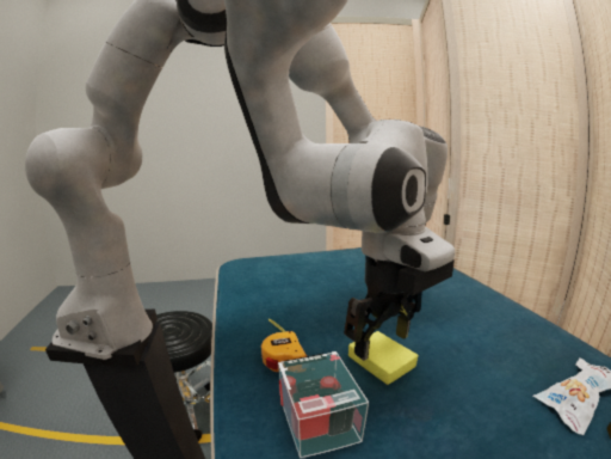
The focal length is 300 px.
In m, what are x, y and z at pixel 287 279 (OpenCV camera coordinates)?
(-0.051, 0.136, 0.822)

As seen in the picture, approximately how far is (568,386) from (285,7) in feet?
1.90

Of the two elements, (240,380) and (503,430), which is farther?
(240,380)

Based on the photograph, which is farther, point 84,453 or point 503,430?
point 84,453

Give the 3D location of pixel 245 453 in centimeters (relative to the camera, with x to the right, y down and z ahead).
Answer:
(-7.3, 27.0, 29.1)

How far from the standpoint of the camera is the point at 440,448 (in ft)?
0.91

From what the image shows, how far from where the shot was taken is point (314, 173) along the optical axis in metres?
0.31

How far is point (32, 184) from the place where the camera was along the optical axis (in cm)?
30.8

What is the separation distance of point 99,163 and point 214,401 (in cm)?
40.1

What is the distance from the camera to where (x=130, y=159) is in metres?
0.46

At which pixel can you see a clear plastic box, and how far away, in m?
[332, 424], 0.282 m

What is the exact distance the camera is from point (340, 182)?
288 mm

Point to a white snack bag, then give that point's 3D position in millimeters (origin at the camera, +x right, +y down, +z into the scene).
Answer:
(571, 408), at (378, 254, 256)

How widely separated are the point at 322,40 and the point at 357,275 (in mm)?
621

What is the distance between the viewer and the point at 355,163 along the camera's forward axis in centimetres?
28.3

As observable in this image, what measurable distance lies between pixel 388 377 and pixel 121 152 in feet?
1.83

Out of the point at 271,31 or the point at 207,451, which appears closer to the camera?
the point at 271,31

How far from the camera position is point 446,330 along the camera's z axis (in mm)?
539

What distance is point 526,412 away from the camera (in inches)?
11.63
